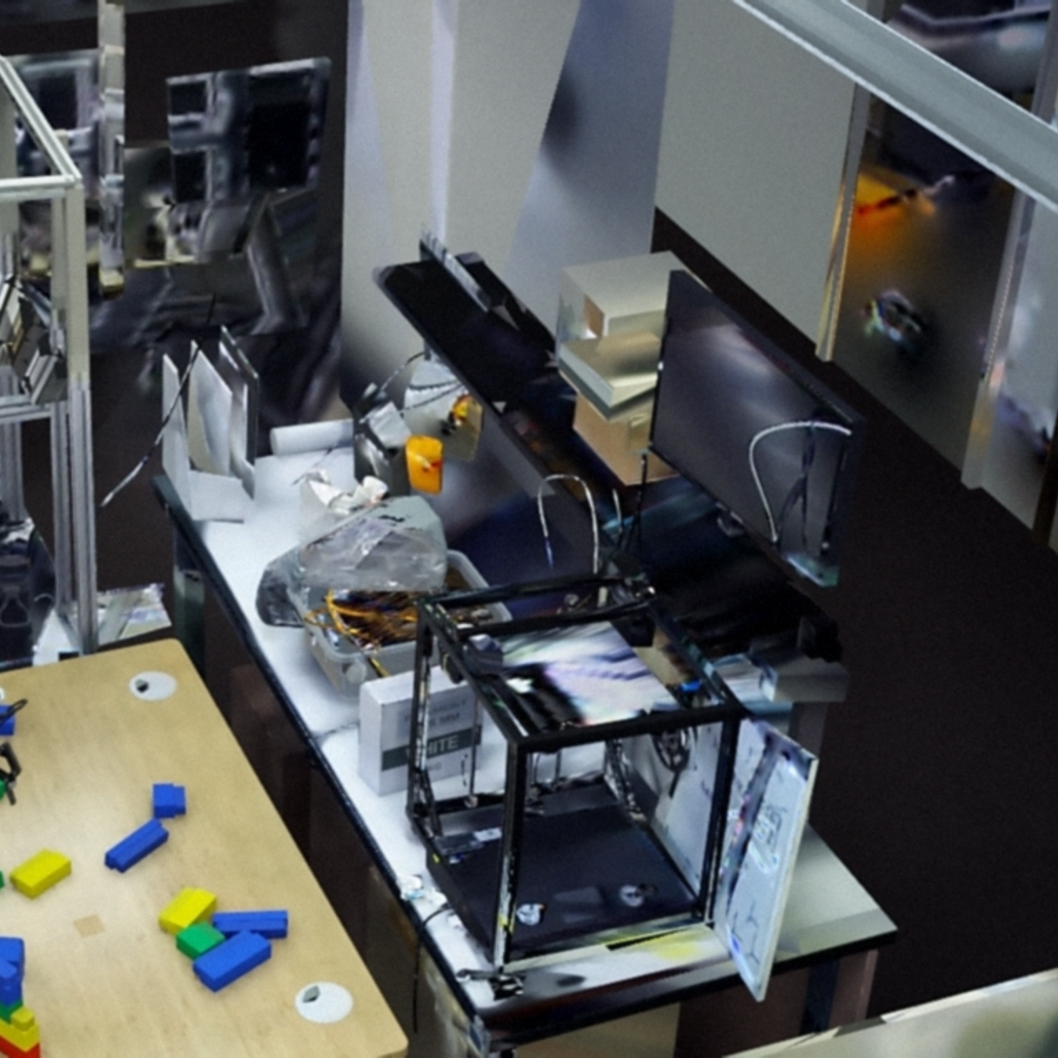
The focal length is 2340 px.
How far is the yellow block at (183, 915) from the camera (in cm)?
417.9
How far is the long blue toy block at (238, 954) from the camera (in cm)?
400.3
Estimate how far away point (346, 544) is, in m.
4.338
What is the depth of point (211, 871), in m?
4.133
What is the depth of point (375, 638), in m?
4.449
